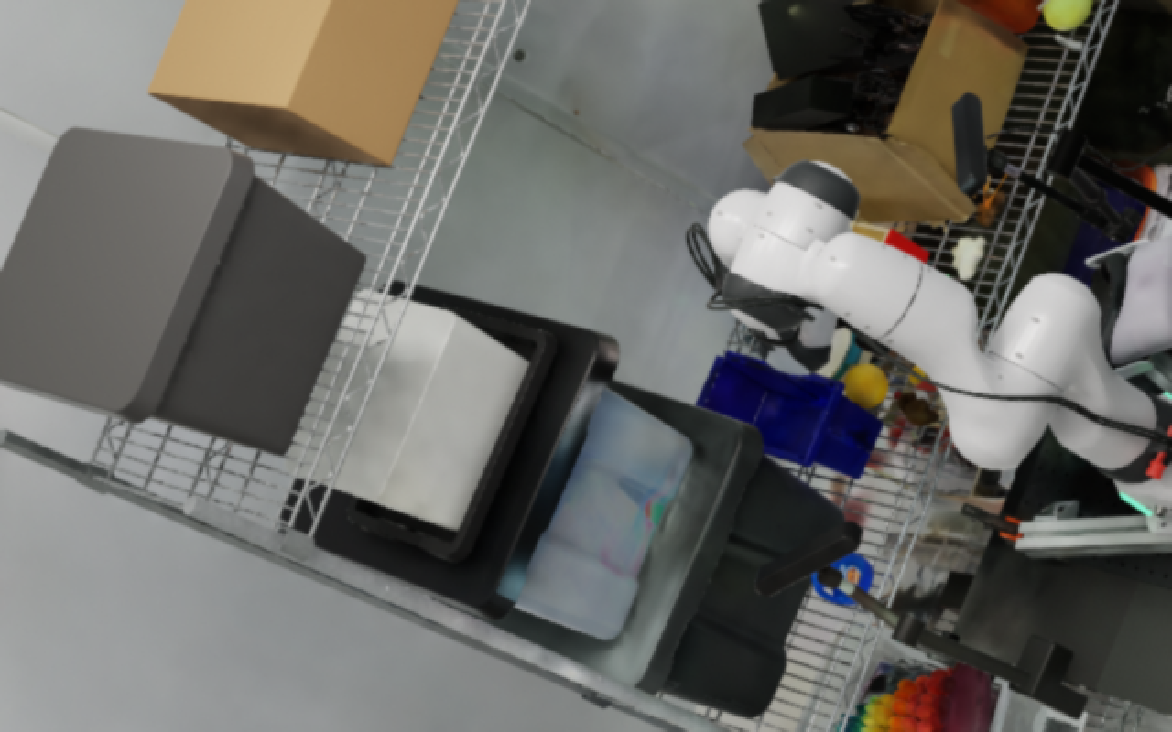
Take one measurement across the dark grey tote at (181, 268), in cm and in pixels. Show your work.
Actual size ≈ 35.6 cm
Endpoints: (136, 424), (218, 146)
Size in the image = √((218 - 136)² + (424 - 146)²) = 290 px
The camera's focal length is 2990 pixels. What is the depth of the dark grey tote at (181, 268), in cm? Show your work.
Distance from the camera = focal length × actual size / size in the image = 2990 × 35.6 / 290 = 367.0 cm
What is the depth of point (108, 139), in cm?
387.8
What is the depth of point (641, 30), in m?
5.342
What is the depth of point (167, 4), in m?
4.747
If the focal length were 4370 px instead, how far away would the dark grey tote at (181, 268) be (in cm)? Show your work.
Distance from the camera = focal length × actual size / size in the image = 4370 × 35.6 / 290 = 536.5 cm
